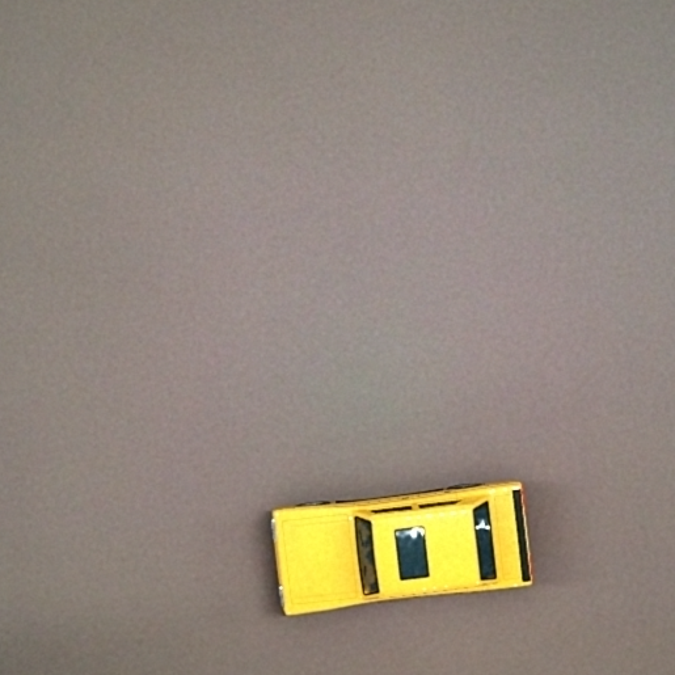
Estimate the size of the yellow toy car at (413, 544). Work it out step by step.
Real size ~ 10.7 cm
Edges: (276, 561), (526, 531)
Apparent size = sqrt((526 - 276)**2 + (561 - 531)**2) = 252 px
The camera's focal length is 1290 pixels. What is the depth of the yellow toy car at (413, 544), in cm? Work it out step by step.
Depth = focal length * real size / apparent size = 1290 * 10.7 / 252 = 54.8 cm
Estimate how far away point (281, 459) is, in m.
0.572
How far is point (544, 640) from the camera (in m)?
0.578
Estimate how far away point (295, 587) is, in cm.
54.8
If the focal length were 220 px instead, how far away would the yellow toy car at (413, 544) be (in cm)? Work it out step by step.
Depth = focal length * real size / apparent size = 220 * 10.7 / 252 = 9.3 cm
